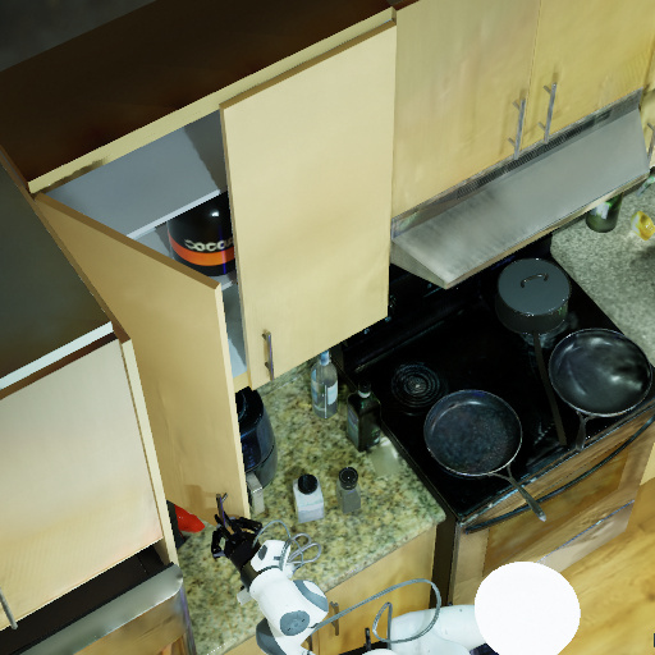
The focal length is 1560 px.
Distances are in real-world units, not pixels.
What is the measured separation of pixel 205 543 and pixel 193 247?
43.42 inches

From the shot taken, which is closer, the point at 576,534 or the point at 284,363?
the point at 284,363

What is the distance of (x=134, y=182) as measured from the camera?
336.1cm

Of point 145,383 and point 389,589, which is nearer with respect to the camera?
point 145,383

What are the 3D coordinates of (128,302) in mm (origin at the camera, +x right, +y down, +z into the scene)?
(-384, -48, 3025)

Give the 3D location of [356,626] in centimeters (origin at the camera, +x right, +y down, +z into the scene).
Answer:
(8.6, 89.6, 469.2)

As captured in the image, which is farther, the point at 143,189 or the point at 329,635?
the point at 329,635

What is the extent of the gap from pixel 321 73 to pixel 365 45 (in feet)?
0.35

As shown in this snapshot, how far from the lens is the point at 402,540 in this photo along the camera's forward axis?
431.7cm

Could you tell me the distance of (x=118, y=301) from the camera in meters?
3.04

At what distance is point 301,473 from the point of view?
4430mm

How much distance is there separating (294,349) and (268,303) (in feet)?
0.86

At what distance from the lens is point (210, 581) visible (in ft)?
13.94

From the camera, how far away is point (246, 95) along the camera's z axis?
305.3 centimetres

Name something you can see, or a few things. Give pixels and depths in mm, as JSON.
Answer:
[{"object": "clear bottle", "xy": [321, 404], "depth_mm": 4462}, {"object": "black frying pan", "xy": [486, 440], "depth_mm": 4411}, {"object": "dark green glass bottle", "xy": [366, 430], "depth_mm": 4372}, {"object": "pot lid", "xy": [543, 292], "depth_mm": 4547}]

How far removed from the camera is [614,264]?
15.815 feet

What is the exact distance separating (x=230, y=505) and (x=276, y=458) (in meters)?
0.83

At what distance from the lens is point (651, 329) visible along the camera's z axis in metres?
4.68
